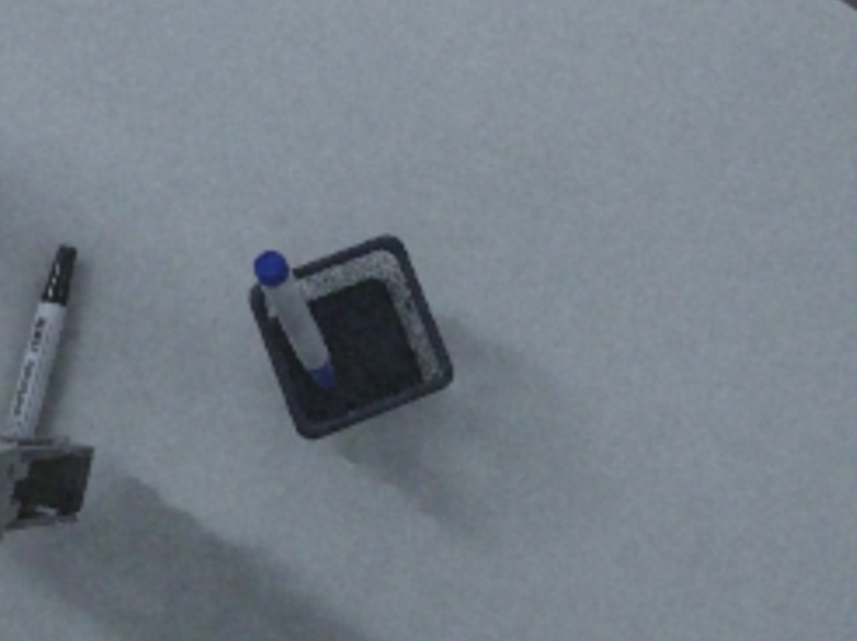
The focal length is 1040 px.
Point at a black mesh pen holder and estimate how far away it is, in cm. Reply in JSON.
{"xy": [374, 343], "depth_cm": 58.1}
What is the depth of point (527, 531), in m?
0.566
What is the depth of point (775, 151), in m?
0.629
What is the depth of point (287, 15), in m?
0.627
